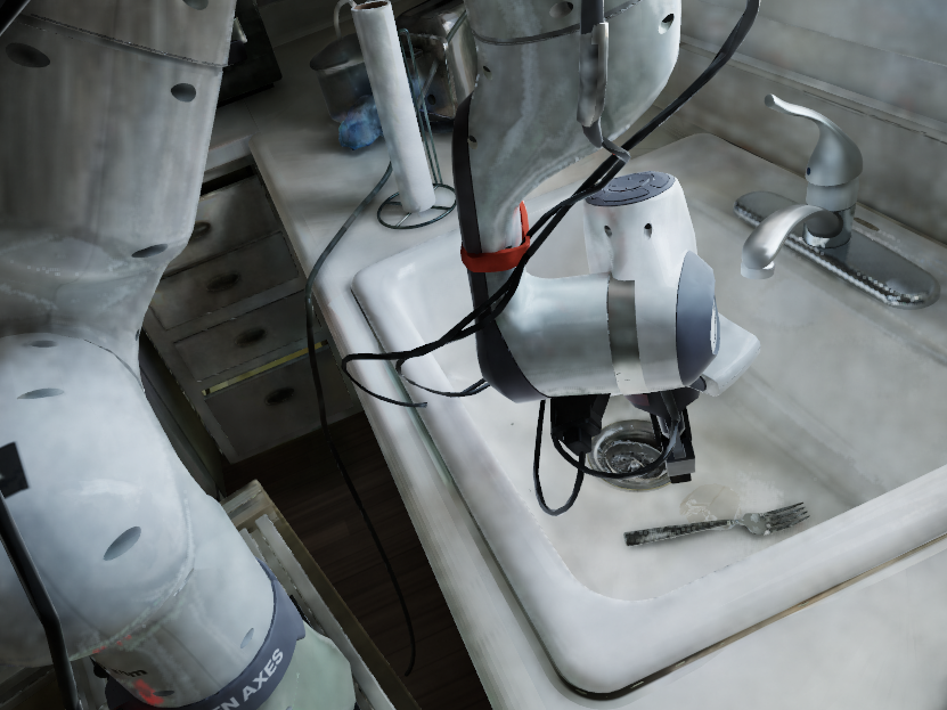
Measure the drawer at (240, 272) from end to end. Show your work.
Physical size: about 33.9 cm
Opposite edges: (152, 308), (289, 253)
Size in pixels = sqrt((289 - 152)^2 + (308 - 253)^2) = 148 px
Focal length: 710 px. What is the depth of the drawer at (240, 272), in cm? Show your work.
Distance from the camera = focal length * physical size / size in pixels = 710 * 33.9 / 148 = 162.6 cm
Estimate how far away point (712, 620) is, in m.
0.500
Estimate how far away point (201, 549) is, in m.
0.376
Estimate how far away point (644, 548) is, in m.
0.771
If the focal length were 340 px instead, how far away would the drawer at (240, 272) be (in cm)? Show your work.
Distance from the camera = focal length * physical size / size in pixels = 340 * 33.9 / 148 = 77.9 cm
